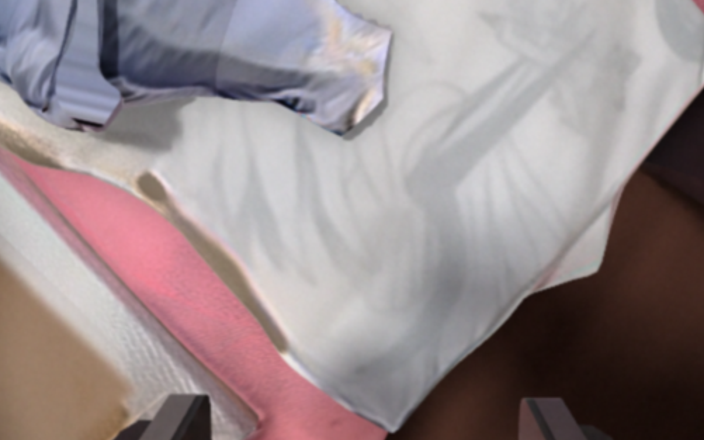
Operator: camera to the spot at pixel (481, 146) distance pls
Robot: 30.9 centimeters
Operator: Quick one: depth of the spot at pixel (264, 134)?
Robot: 31.0 centimeters
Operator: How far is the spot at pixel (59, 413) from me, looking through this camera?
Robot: 36.4 centimeters
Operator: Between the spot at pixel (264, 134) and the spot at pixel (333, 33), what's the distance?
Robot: 4.6 centimeters
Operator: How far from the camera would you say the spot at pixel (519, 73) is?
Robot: 30.4 centimeters
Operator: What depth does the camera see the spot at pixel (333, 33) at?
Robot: 29.3 centimeters
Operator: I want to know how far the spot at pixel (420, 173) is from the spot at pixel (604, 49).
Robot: 8.4 centimeters
